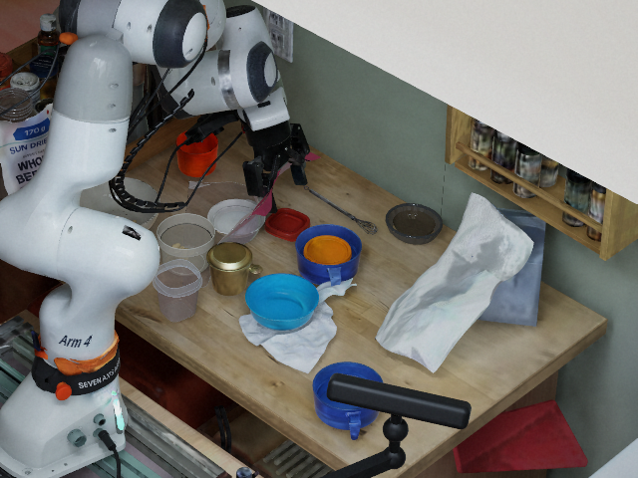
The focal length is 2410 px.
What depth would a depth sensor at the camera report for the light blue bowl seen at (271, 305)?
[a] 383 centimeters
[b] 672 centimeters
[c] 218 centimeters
a
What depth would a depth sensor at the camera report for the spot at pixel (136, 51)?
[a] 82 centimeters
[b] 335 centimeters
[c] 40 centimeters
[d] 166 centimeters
b
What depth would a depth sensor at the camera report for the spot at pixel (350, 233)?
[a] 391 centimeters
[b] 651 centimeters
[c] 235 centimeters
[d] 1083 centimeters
a
